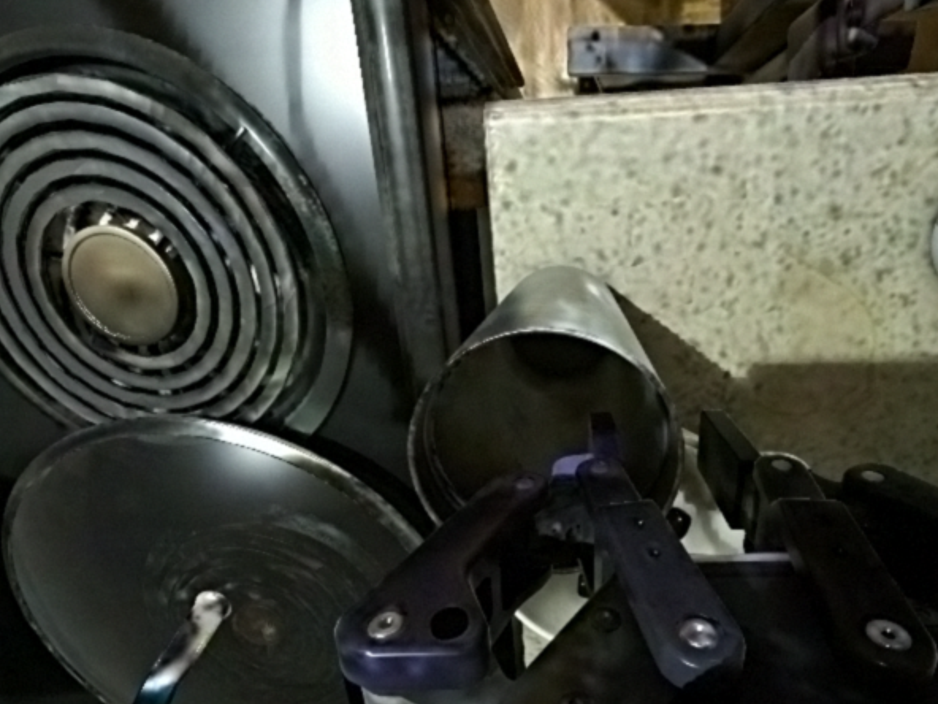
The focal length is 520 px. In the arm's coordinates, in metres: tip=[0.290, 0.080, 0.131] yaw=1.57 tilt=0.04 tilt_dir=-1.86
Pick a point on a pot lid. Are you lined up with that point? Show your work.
Pot lid: at (127, 533)
Where the gripper would land: (641, 399)
Error right in the image ≈ -0.278 m
Error up in the image ≈ -0.093 m
Image right, in the arm's axes = (cos(yaw), sin(yaw)) = (cos(1.57), sin(1.57)) = (0.001, 1.000)
Image up, in the arm's axes = (-sin(yaw), cos(yaw)) = (-1.000, 0.001)
Move = error right × image right + error up × image up = -0.278 × (0.001, 1.000) + (-0.093) × (-1.000, 0.001) = (0.093, -0.278) m
Target = tip + move = (0.290, 0.080) + (0.093, -0.278) = (0.383, -0.198) m
Distance to move = √(0.093² + (-0.278)²) = 0.293 m
Lined up (within 0.02 m)? 0.293 ≥ 0.02, so no
